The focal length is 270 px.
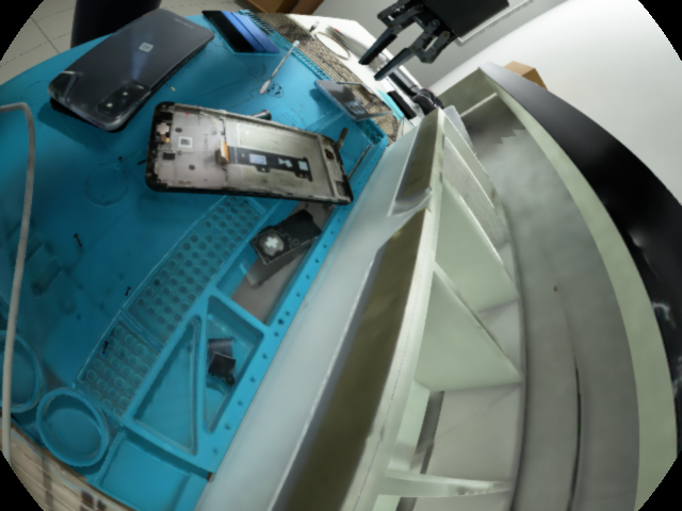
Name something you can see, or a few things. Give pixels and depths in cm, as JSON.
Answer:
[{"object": "dark phone back cover", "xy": [133, 55], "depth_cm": 12.3}, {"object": "black phone component", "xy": [280, 235], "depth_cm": 17.3}, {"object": "small dark phone component", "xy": [228, 347], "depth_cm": 13.3}]

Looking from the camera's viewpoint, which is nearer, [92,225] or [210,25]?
[92,225]

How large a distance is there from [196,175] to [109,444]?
0.157m

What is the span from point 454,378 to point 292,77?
35.3 cm

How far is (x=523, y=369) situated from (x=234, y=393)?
8.22 inches

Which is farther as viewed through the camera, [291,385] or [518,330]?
[518,330]

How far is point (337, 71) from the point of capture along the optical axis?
358mm

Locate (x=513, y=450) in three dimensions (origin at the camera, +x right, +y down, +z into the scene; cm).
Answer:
(12.3, 13.9, 12.9)

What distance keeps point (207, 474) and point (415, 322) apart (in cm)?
13.3

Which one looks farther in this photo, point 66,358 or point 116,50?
point 116,50

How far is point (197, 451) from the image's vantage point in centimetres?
9.3

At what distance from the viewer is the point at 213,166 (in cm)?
15.0

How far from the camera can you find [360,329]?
0.101 metres

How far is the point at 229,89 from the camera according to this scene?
0.652 feet

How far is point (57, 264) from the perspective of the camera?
3.26 inches

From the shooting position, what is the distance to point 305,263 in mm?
180

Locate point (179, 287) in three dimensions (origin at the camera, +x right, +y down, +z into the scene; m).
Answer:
(-0.088, 0.018, 0.129)

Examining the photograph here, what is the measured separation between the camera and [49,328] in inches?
2.82
